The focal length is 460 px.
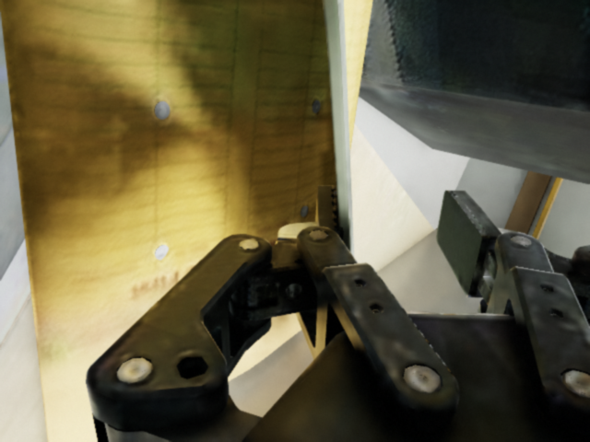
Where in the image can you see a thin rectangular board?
[342, 143]

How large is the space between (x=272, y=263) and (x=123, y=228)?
0.433ft

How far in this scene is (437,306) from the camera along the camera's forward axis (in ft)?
1.41

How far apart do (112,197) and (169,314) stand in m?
0.14

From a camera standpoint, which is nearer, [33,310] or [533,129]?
[33,310]

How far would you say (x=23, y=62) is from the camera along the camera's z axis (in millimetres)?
172

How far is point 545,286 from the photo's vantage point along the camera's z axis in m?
0.10

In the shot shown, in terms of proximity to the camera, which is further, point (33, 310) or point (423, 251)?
point (423, 251)

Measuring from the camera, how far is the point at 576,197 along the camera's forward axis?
3.205 feet

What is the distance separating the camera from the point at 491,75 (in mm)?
440

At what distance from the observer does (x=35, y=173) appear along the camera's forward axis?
188 mm

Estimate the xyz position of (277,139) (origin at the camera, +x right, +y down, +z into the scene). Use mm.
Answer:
(-11, -52, 289)

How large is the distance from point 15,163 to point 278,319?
21.0 centimetres

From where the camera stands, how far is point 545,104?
1.362 feet

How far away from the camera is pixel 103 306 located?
0.23 metres

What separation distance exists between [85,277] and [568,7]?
451 mm

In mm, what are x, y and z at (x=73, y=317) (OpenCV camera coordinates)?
(-107, 47, 220)

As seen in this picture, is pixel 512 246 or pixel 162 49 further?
pixel 162 49
